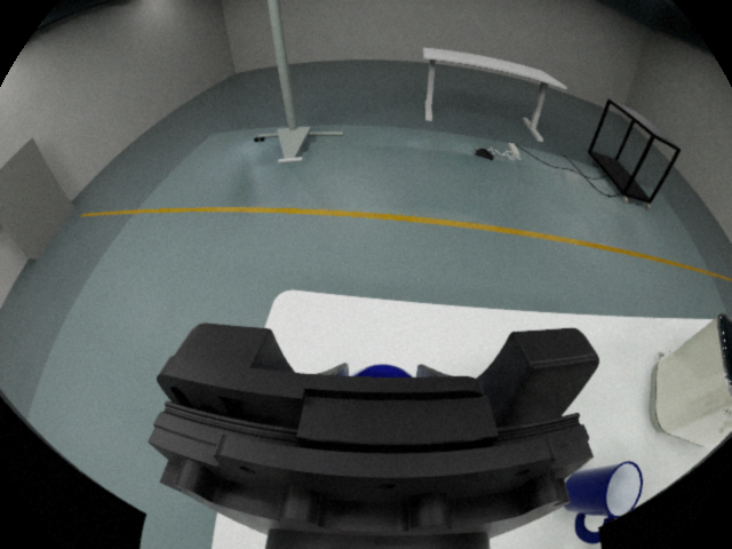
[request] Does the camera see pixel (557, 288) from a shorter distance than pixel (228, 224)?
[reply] Yes
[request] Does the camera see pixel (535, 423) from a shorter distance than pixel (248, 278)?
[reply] Yes
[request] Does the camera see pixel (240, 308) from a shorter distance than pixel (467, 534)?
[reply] No
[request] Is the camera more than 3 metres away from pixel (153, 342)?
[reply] No
